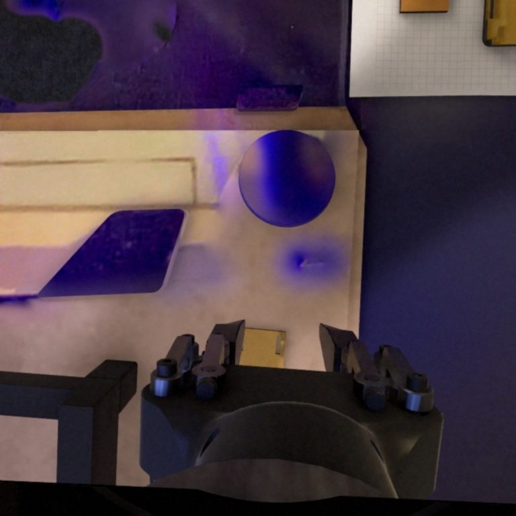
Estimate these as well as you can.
Across and up/down, how far is the point at (303, 220) from where the TCP is pointing?
=> Right by 0.5 inches / up by 2.5 inches.
Across and up/down, how far is the dark round jar from where the TCP is pointing?
=> Left by 0.2 inches / up by 3.4 inches.
Across and up/down, how far is the point at (134, 330) from where the TCP is pointing?
=> Left by 4.2 inches / down by 0.7 inches.
Give me the fingertip distance to the point at (45, 314).
=> 7.0 inches.
Moving forward 1 inch along where it's aimed, does the hand stay short of the dark round jar? True or false?
=> False.
